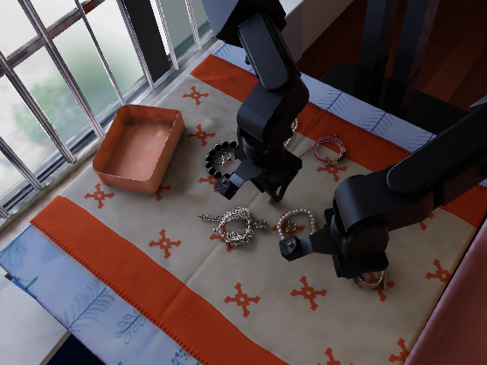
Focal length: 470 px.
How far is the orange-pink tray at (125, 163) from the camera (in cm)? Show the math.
Real span ≈ 18.8 cm
Opposite edges: (119, 188), (154, 106)
Span in pixels = √((154 - 119)² + (188 - 106)²) = 89 px
Depth = focal length · real span / span in pixels = 470 · 18.8 / 89 = 99.3 cm
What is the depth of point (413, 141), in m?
0.929
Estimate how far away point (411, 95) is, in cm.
130.1
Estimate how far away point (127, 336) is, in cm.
76.7
